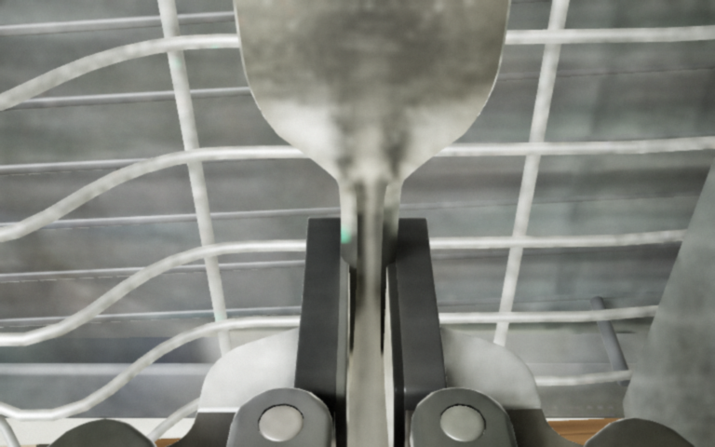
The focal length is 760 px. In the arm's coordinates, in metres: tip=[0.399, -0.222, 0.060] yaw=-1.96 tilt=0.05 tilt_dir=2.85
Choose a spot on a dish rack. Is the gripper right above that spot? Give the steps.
Dish rack: at (21, 95)
Going straight down, the gripper lands at: (361, 3)
Error right in the picture ≈ -0.068 m
Error up in the picture ≈ 0.011 m, after correcting for the viewing angle (in raw pixels, the point is below the landing spot)
Picture right, in the arm's axes = (cos(yaw), sin(yaw)) = (cos(-1.96), sin(-1.96)) = (-0.379, -0.925)
Picture up, in the arm's axes = (-sin(yaw), cos(yaw)) = (0.925, -0.379)
Move = error right × picture right + error up × picture up = -0.068 × (-0.379, -0.925) + 0.011 × (0.925, -0.379) = (0.036, 0.059) m
New position = tip + move = (0.399, -0.222) + (0.036, 0.059) = (0.435, -0.163) m
Length of the move = √(0.036² + 0.059²) = 0.069 m
Lined up (within 0.02 m)? 0.069 ≥ 0.02, so no
